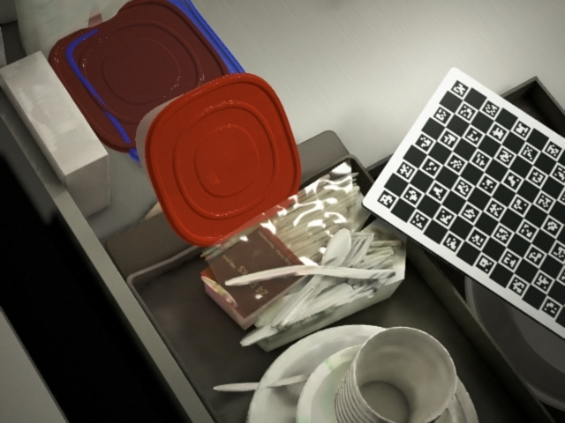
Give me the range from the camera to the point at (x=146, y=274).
About 1.148 meters.
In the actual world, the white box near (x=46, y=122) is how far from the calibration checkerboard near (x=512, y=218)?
About 0.490 meters.
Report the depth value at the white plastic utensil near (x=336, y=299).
About 1.129 meters.
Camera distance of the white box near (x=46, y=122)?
About 1.150 meters.
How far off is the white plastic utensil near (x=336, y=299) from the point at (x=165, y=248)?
About 0.193 meters.
